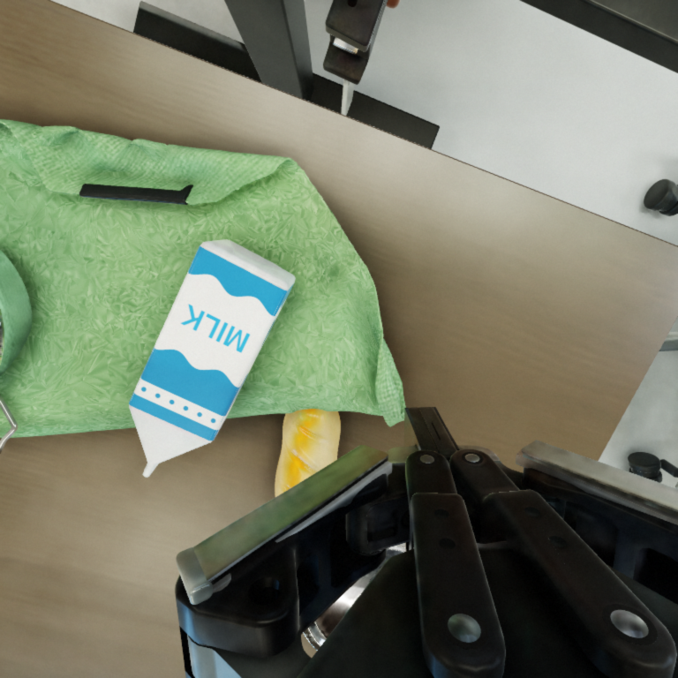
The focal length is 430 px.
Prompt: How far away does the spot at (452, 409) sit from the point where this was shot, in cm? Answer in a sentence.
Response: The estimated depth of the spot at (452, 409) from the camera is 23.1 centimeters.

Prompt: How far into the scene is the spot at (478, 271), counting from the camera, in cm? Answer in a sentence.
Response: The camera is separated from the spot at (478, 271) by 21.3 centimeters.

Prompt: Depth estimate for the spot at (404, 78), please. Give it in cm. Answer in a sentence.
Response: The distance between the lens and the spot at (404, 78) is 83.6 centimeters.

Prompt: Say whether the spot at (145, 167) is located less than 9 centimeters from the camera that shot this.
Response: No.

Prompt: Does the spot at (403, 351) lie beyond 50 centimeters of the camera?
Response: No.

